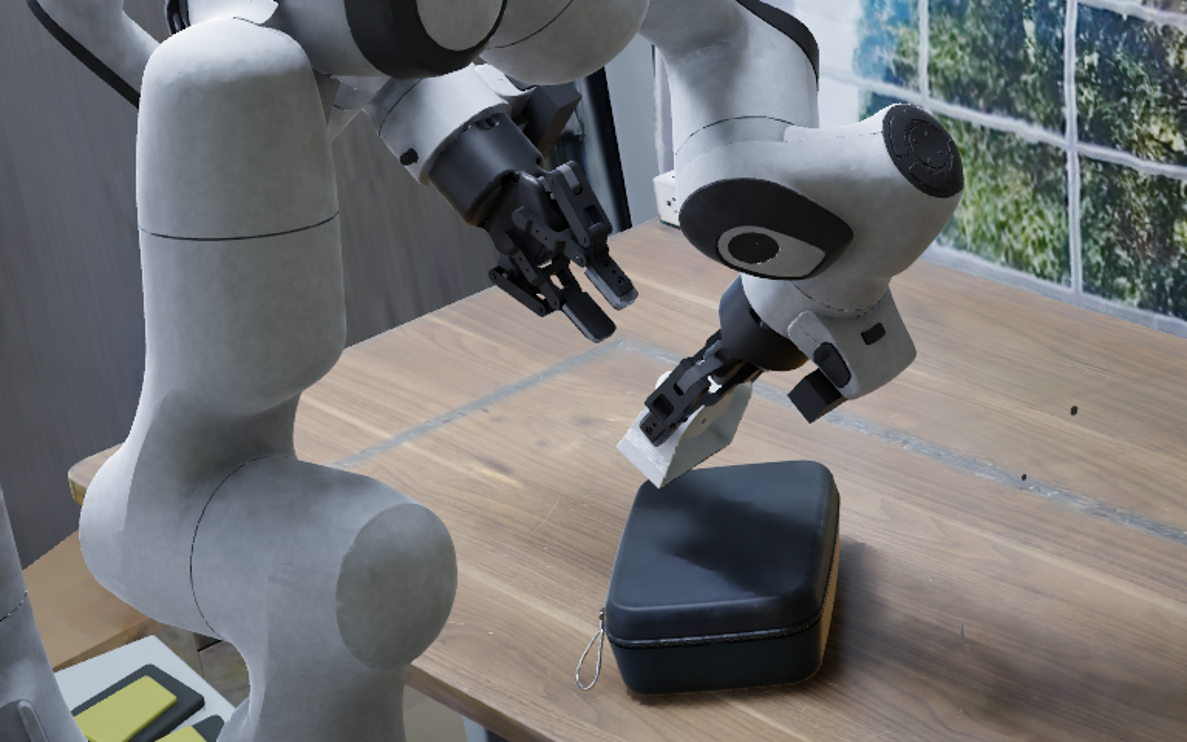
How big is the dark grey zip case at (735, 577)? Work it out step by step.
True size ≈ 16.4 cm
Endpoints: (610, 577), (837, 577)
Size in the image = 837 - 610 = 227 px
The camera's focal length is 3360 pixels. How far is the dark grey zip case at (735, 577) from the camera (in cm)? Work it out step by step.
Distance = focal length · true size / size in the image = 3360 · 16.4 / 227 = 242.7 cm
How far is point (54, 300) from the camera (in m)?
4.268
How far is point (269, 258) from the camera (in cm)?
180.5
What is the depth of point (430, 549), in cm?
182.3
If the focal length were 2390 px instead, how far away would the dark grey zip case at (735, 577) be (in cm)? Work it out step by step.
Distance = focal length · true size / size in the image = 2390 · 16.4 / 227 = 172.7 cm
